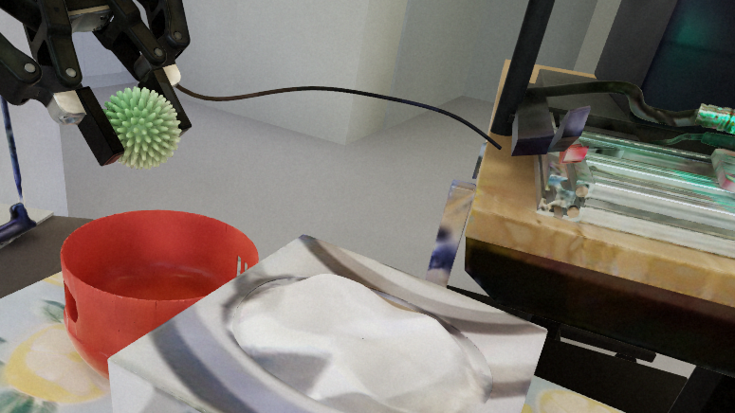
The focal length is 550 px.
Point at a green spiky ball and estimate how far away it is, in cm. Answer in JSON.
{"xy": [146, 140], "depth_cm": 28.8}
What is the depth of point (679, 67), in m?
0.644
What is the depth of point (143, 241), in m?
0.396
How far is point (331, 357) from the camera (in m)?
0.169
